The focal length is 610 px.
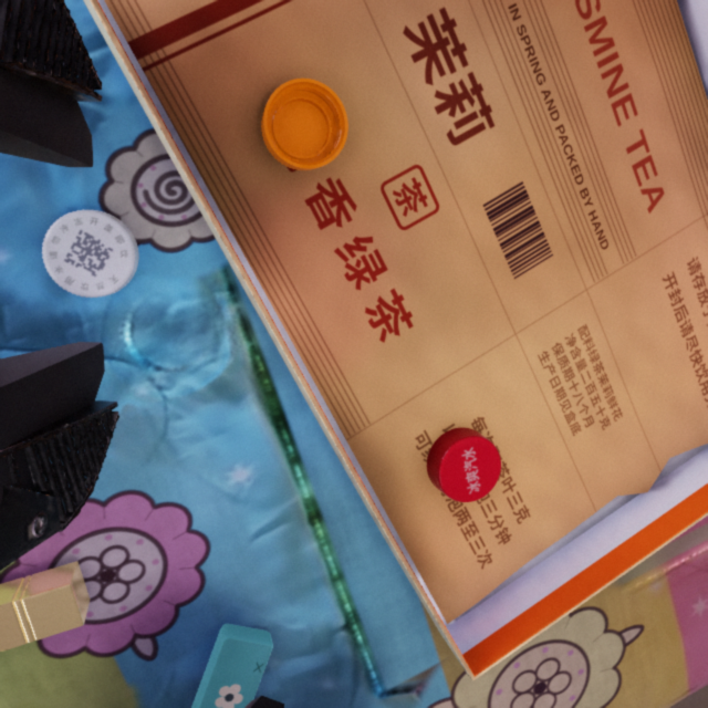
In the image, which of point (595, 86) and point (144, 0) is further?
point (595, 86)

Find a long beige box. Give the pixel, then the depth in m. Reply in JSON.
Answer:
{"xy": [49, 603], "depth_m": 0.221}

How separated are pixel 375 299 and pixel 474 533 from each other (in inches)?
4.71

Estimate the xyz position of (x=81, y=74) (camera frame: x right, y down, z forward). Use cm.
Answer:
(-6.9, -7.1, 15.6)

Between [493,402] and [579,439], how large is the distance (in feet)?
0.165

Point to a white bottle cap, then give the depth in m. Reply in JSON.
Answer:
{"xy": [102, 269], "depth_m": 0.213}

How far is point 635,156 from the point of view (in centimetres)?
27.5

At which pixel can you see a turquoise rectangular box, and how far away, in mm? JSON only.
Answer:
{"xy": [220, 683], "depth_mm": 252}

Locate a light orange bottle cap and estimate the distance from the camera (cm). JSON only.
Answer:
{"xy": [315, 137], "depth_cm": 23.3}

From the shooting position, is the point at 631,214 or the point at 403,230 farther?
the point at 631,214

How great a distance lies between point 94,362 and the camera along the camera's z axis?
0.180 meters

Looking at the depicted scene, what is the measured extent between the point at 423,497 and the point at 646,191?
0.172 metres

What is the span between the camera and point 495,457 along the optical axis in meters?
0.265

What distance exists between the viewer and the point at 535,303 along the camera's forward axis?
0.273 meters

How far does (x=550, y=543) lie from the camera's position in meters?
0.297

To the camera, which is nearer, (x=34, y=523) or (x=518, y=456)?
(x=34, y=523)

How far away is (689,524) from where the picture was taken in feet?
0.917

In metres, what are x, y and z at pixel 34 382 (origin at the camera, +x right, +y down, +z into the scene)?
(-0.073, 0.006, 0.141)

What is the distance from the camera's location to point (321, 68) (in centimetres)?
23.1

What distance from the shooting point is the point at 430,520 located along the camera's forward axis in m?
0.276

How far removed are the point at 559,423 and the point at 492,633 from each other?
0.099m

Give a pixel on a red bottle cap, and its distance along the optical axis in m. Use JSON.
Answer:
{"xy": [454, 467], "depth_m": 0.261}
